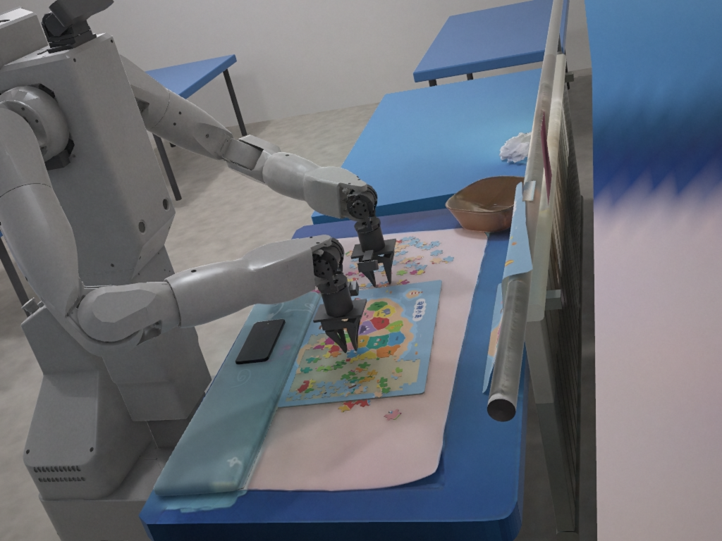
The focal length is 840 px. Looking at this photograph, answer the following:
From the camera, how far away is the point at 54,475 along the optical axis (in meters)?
1.99

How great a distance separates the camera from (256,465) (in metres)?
1.52

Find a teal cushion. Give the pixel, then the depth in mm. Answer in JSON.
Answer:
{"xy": [218, 455], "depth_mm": 1533}

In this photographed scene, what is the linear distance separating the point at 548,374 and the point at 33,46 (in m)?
1.24

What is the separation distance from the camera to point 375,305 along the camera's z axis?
1950 millimetres

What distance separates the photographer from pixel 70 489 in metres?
2.00

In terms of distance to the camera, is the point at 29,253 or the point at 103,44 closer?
the point at 29,253

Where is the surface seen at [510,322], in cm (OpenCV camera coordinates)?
(23.4, 8.2, 131.3)

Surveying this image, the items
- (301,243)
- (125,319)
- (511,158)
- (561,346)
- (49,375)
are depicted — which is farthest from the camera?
(511,158)

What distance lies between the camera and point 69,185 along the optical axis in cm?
176.3

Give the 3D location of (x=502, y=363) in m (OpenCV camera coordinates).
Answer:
(0.205, 0.135, 1.220)

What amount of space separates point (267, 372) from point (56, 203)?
1.787 ft

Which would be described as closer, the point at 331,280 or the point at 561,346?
the point at 331,280

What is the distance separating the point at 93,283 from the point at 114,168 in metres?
0.29

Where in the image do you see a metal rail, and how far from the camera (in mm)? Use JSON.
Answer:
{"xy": [500, 387], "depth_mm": 1171}

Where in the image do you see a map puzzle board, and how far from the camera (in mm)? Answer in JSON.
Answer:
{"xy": [390, 329], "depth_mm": 1837}

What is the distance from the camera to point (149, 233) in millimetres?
1834

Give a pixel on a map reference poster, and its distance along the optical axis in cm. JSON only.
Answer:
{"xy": [518, 263], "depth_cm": 146.3}

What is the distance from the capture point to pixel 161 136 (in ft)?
6.84

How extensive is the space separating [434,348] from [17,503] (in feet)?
4.88

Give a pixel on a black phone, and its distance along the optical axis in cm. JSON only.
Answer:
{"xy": [266, 337], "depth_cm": 189.2}

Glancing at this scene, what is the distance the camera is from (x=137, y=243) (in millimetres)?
1795
